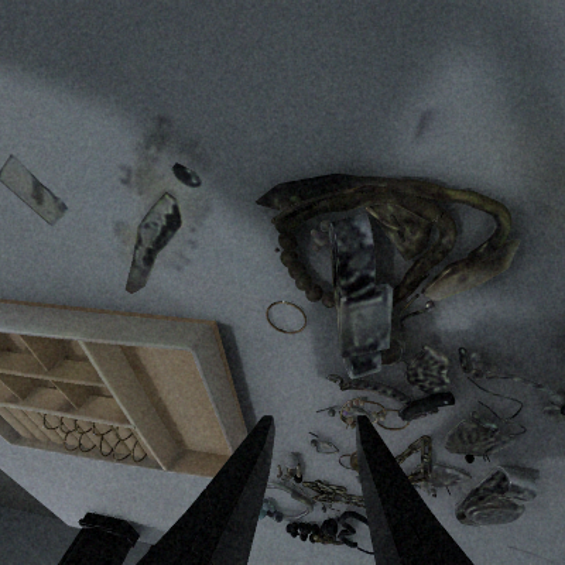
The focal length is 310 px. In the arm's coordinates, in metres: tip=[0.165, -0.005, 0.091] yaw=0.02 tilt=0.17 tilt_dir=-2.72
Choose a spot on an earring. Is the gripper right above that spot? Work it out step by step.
Earring: pixel (466, 445)
Going straight down, the gripper lands at: (334, 328)
Gap right in the picture ≈ 0.090 m
Gap up in the picture ≈ -0.087 m
Picture right, in the arm's axes = (cos(yaw), sin(yaw)) = (cos(0.02), sin(0.02)) = (1.000, 0.020)
Picture up, in the arm's axes = (-sin(yaw), cos(yaw)) = (-0.020, 1.000)
Move = gap right × picture right + gap up × picture up = 0.090 × (1.000, 0.020) + (-0.087) × (-0.020, 1.000) = (0.092, -0.085) m
New position = tip + move = (0.165, -0.005) + (0.092, -0.085) = (0.257, -0.090) m
Length of the move = √(0.092² + (-0.085)²) = 0.125 m
Lined up (within 0.02 m)? 0.125 ≥ 0.02, so no
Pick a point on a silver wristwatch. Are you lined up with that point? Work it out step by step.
Silver wristwatch: pixel (360, 302)
Going straight down, the gripper lands at: (334, 328)
Gap right in the picture ≈ 0.014 m
Gap up in the picture ≈ 0.036 m
Picture right, in the arm's axes = (cos(yaw), sin(yaw)) = (cos(0.02), sin(0.02)) = (1.000, 0.020)
Picture up, in the arm's axes = (-sin(yaw), cos(yaw)) = (-0.020, 1.000)
Move = gap right × picture right + gap up × picture up = 0.014 × (1.000, 0.020) + 0.036 × (-0.020, 1.000) = (0.013, 0.036) m
New position = tip + move = (0.165, -0.005) + (0.013, 0.036) = (0.178, 0.031) m
Length of the move = √(0.013² + 0.036²) = 0.038 m
Lined up (within 0.02 m)? 0.038 ≥ 0.02, so no
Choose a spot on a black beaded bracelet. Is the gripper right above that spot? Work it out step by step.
Black beaded bracelet: pixel (317, 534)
Going straight down, the gripper lands at: (334, 328)
Gap right in the picture ≈ -0.013 m
Gap up in the picture ≈ -0.281 m
Picture right, in the arm's axes = (cos(yaw), sin(yaw)) = (cos(0.02), sin(0.02)) = (1.000, 0.020)
Picture up, in the arm's axes = (-sin(yaw), cos(yaw)) = (-0.020, 1.000)
Move = gap right × picture right + gap up × picture up = -0.013 × (1.000, 0.020) + (-0.281) × (-0.020, 1.000) = (-0.007, -0.281) m
New position = tip + move = (0.165, -0.005) + (-0.007, -0.281) = (0.158, -0.286) m
Length of the move = √((-0.007)² + (-0.281)²) = 0.281 m
Lined up (within 0.02 m)? 0.281 ≥ 0.02, so no
